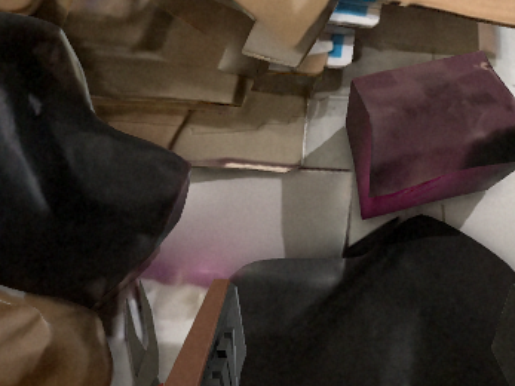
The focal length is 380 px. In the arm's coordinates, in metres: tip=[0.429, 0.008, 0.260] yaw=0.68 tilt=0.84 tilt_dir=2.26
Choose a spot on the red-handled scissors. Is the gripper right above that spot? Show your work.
Red-handled scissors: at (143, 361)
Spot straight below the gripper: (336, 327)
Error right in the picture ≈ -0.171 m
Error up in the picture ≈ -0.028 m
Picture right, in the arm's axes = (cos(yaw), sin(yaw)) = (cos(0.68), sin(0.68)) = (0.778, 0.629)
Picture up, in the arm's axes = (-sin(yaw), cos(yaw)) = (-0.629, 0.778)
Move = error right × picture right + error up × picture up = -0.171 × (0.778, 0.629) + (-0.028) × (-0.629, 0.778) = (-0.115, -0.129) m
Target = tip + move = (0.429, 0.008) + (-0.115, -0.129) = (0.314, -0.121) m
Distance to move = √((-0.115)² + (-0.129)²) = 0.173 m
Lined up (within 0.02 m)? 0.173 ≥ 0.02, so no
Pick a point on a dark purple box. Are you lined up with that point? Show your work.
Dark purple box: at (441, 144)
Spot straight below the gripper: (336, 327)
Error right in the picture ≈ 0.089 m
Error up in the picture ≈ 0.145 m
Picture right, in the arm's axes = (cos(yaw), sin(yaw)) = (cos(0.68), sin(0.68)) = (0.778, 0.629)
Picture up, in the arm's axes = (-sin(yaw), cos(yaw)) = (-0.629, 0.778)
Move = error right × picture right + error up × picture up = 0.089 × (0.778, 0.629) + 0.145 × (-0.629, 0.778) = (-0.022, 0.169) m
Target = tip + move = (0.429, 0.008) + (-0.022, 0.169) = (0.407, 0.177) m
Distance to move = √((-0.022)² + 0.169²) = 0.170 m
Lined up (within 0.02 m)? 0.170 ≥ 0.02, so no
